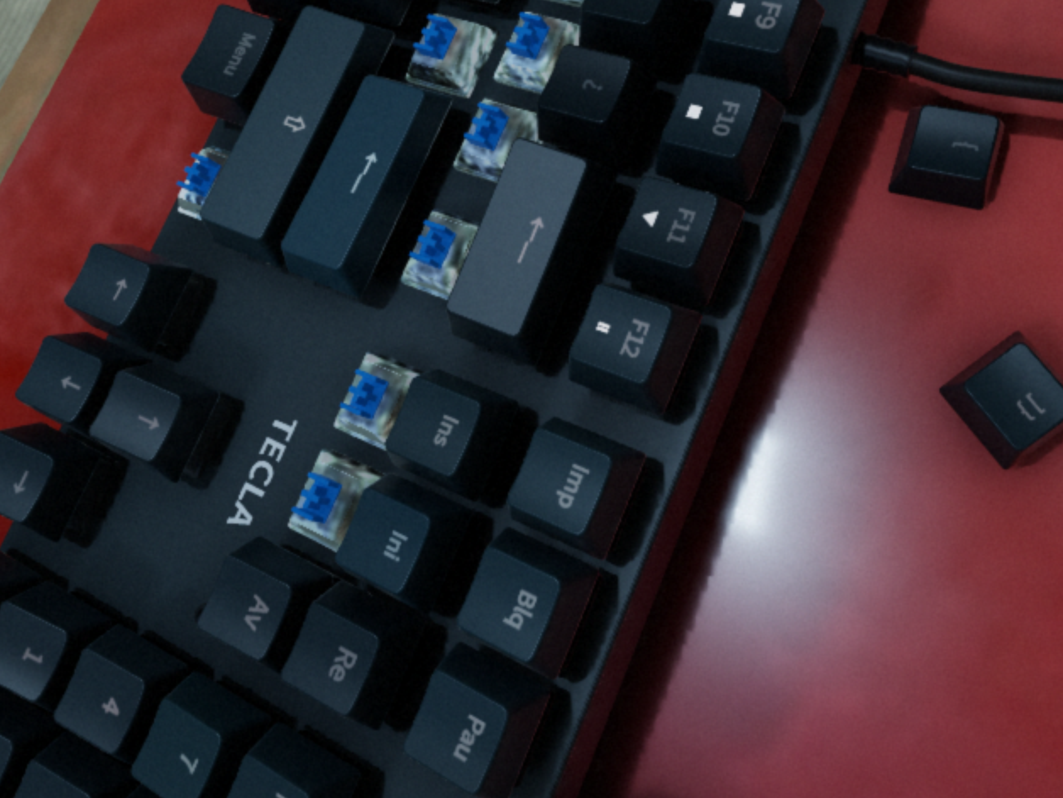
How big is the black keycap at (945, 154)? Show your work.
Real size ≈ 1.8 cm
Opposite edges: (900, 143), (995, 167)
Apparent size = √((995 - 900)² + (167 - 143)²) = 98 px
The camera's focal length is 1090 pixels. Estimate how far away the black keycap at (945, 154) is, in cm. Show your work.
Distance = focal length × real size / apparent size = 1090 × 1.8 / 98 = 20.0 cm
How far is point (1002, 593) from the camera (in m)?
0.184
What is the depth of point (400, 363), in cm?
20.1
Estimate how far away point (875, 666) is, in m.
0.186
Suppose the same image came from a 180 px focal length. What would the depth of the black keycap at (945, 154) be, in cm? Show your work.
Distance = focal length × real size / apparent size = 180 × 1.8 / 98 = 3.3 cm
